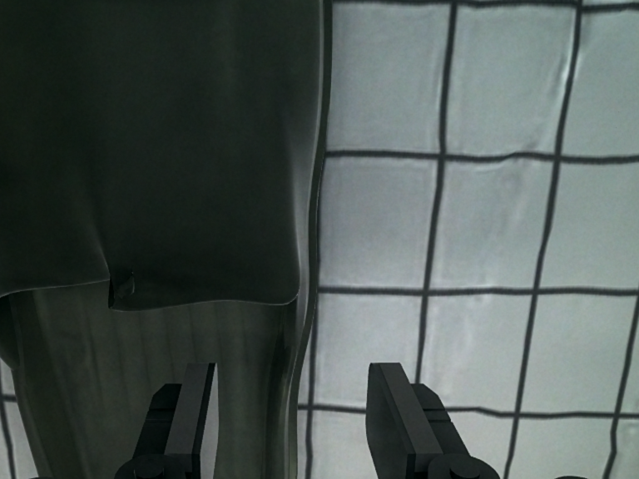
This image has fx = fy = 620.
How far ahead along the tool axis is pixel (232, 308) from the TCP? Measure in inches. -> 2.4 inches
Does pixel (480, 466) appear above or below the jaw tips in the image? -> below
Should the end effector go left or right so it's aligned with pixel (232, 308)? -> left
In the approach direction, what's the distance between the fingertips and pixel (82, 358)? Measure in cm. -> 5.9 centimetres
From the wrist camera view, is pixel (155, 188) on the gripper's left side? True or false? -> true
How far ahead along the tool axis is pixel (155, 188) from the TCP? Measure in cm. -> 0.7 centimetres
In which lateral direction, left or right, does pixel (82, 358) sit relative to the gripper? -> left
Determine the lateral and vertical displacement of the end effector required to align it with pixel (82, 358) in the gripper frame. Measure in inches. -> 2.7 inches left, 0.7 inches down
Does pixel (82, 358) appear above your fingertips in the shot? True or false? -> true
